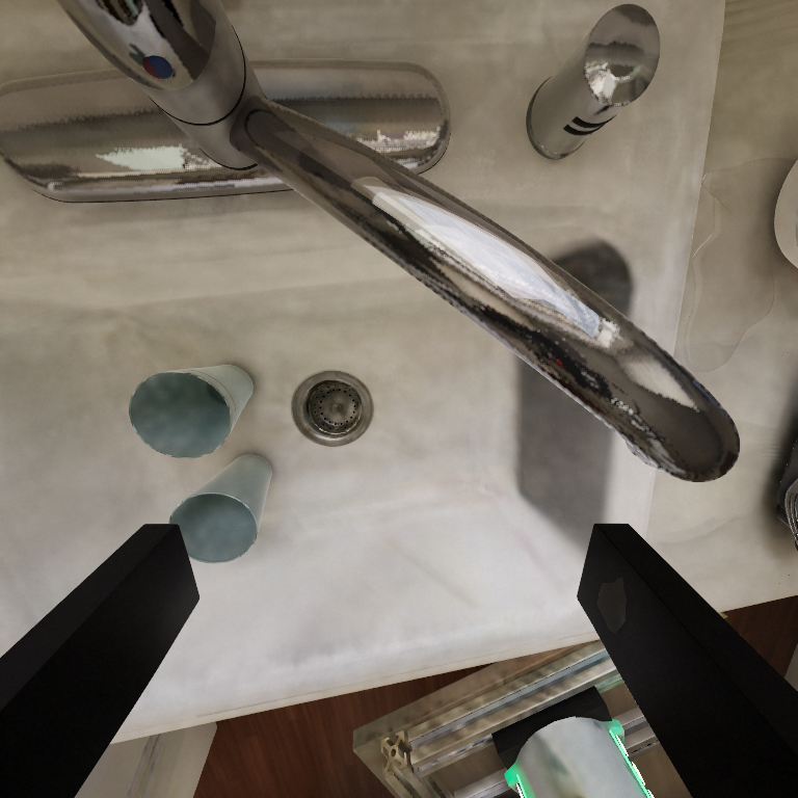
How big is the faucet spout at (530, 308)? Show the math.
True span ~ 22.8 cm
Edge pixels: (252, 95), (733, 465)
Span in the image = sqrt((733 - 252)**2 + (465 - 95)**2) = 607 px
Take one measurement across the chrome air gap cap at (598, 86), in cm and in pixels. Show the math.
True span ~ 4.1 cm
Edge pixels: (567, 59), (623, 109)
Span in the image = sqrt((623 - 567)**2 + (109 - 59)**2) = 75 px
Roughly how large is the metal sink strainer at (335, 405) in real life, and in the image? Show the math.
True span ~ 7.9 cm
Edge pixels: (335, 381), (335, 434)
Span in the image = 434 - 381 = 53 px
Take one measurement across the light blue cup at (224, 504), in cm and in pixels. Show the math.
True span ~ 8.6 cm
Edge pixels: (207, 482), (254, 543)
Span in the image = sqrt((254 - 207)**2 + (543 - 482)**2) = 77 px
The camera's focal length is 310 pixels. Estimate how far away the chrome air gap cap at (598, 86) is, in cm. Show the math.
Distance = focal length * true span / span in the image = 310 * 4.1 / 75 = 16.9 cm
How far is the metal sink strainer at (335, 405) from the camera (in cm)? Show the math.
Distance = focal length * true span / span in the image = 310 * 7.9 / 53 = 46.2 cm
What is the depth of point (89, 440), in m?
0.33
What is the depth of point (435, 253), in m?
0.10
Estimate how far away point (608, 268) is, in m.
0.25
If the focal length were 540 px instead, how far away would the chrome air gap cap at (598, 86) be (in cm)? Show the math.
Distance = focal length * true span / span in the image = 540 * 4.1 / 75 = 29.5 cm
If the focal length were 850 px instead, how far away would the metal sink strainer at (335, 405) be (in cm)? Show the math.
Distance = focal length * true span / span in the image = 850 * 7.9 / 53 = 126.7 cm
